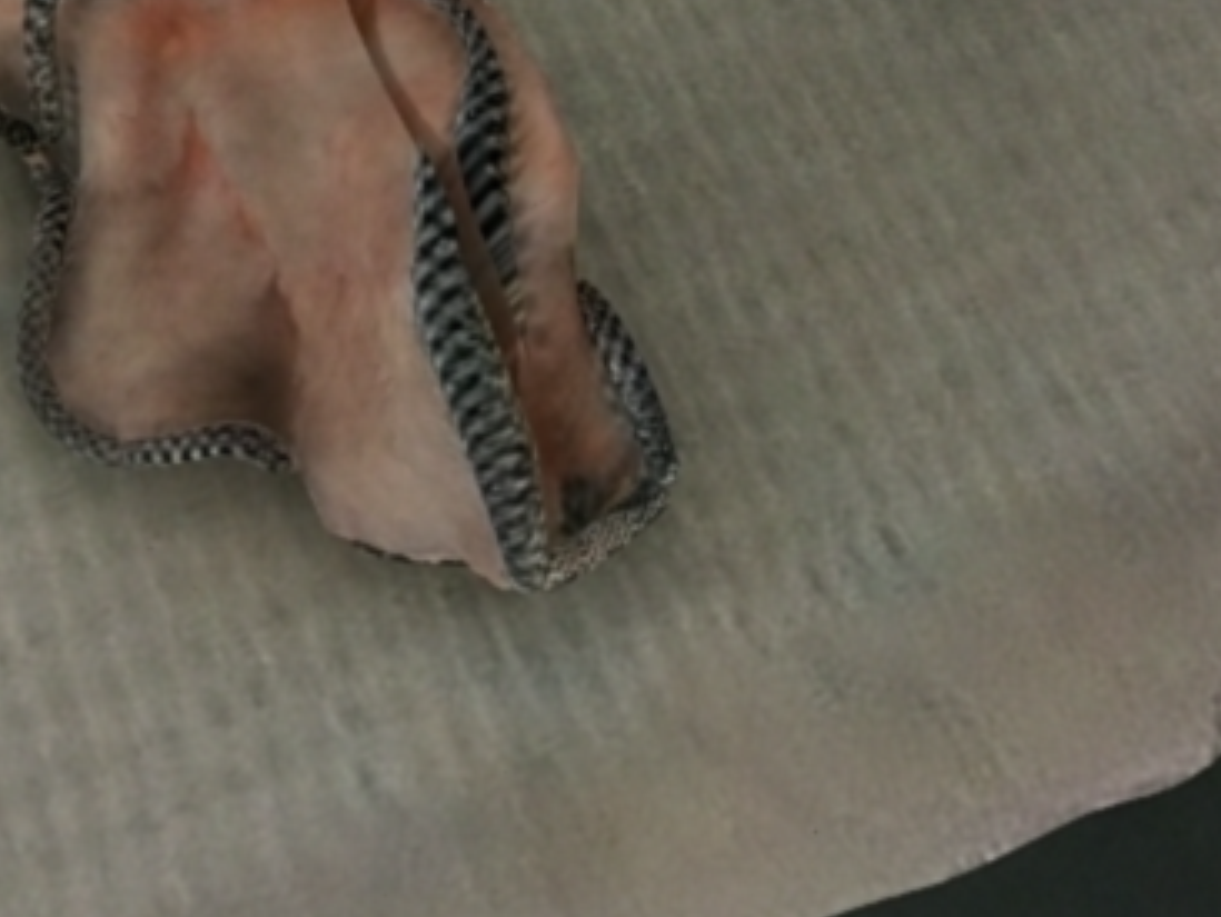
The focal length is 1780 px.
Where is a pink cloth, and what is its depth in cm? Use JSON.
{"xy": [228, 278], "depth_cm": 30.0}
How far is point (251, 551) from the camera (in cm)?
31.9
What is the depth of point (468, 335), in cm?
26.9
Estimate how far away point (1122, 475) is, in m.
0.338
